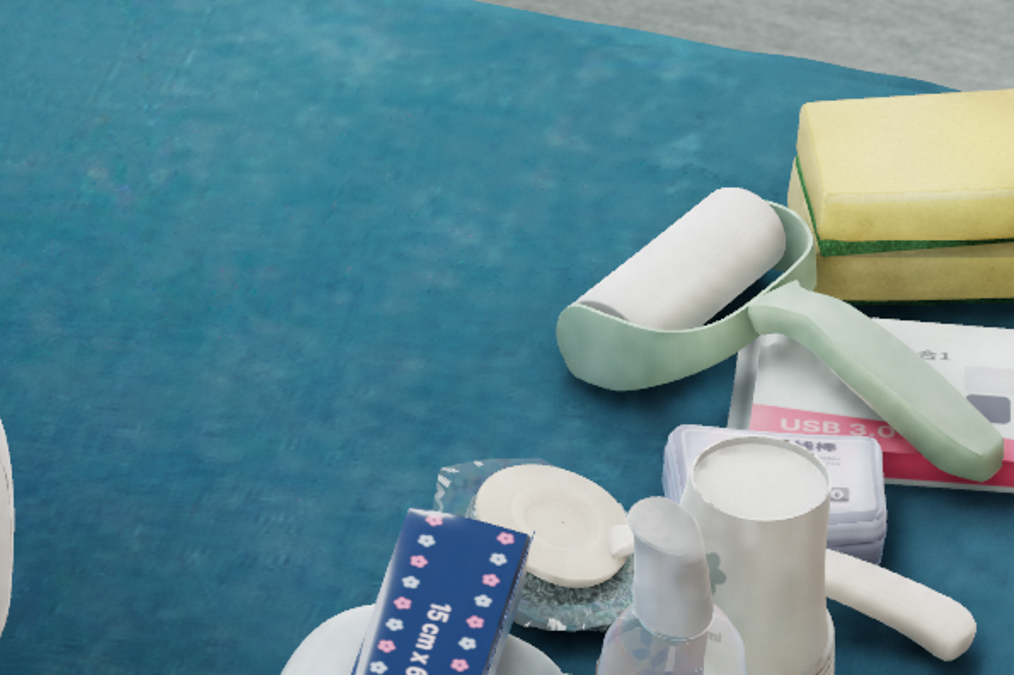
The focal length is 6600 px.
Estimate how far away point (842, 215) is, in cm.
283.3
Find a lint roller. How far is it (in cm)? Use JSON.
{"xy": [728, 229], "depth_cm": 283.7}
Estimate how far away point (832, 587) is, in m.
2.68
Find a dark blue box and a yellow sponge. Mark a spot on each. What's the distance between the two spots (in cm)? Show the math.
Dark blue box: at (435, 621), depth ≈ 245.0 cm
Yellow sponge: at (863, 152), depth ≈ 285.3 cm
Difference in the image plane ≈ 22.5 cm
Depth difference = 285.3 - 245.0 = 40.3 cm
Distance = √(difference in the image plane² + depth difference²) = √(22.5² + 40.3²) = 46.2 cm
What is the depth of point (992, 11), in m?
4.35
